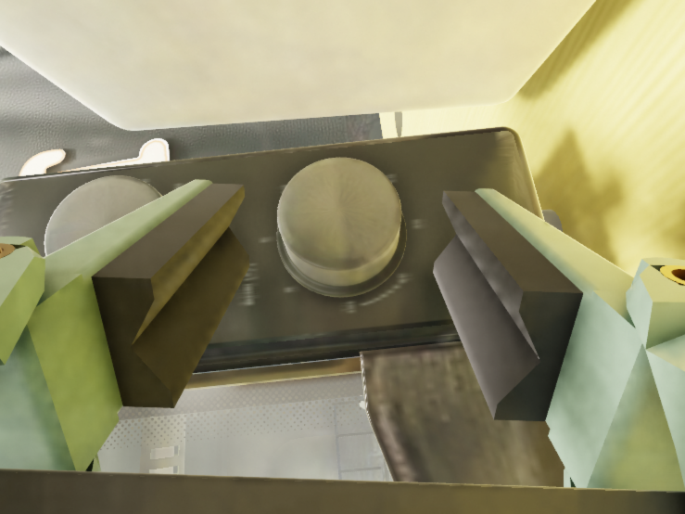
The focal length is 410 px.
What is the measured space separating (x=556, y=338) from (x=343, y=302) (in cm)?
7.0

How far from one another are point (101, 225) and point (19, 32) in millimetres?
48

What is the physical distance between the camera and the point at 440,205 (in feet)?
0.419

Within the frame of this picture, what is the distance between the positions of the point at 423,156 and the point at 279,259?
57mm

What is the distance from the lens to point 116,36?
0.102m

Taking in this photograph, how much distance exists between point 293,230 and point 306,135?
2.274 feet

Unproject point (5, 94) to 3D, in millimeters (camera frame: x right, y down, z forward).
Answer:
(-709, -342, 873)

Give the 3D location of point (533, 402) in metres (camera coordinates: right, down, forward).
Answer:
(0.027, 0.021, 0.058)

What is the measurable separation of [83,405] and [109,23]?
3.50 inches

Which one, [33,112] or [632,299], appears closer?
[632,299]

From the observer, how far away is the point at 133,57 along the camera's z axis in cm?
11.0

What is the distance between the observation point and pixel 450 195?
0.305ft

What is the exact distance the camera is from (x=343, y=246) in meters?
0.106

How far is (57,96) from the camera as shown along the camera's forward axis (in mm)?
868

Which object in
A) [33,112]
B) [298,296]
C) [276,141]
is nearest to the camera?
[298,296]

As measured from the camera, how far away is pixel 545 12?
10.3 centimetres

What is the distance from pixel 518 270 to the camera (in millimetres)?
57

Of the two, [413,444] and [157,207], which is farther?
[413,444]

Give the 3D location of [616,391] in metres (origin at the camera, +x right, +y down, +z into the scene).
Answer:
(0.030, 0.015, 0.044)

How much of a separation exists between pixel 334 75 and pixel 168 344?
3.81 inches

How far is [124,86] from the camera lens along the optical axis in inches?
4.92

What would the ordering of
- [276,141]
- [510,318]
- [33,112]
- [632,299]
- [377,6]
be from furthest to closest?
[33,112] → [276,141] → [377,6] → [510,318] → [632,299]

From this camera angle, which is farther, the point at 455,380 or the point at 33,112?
the point at 33,112
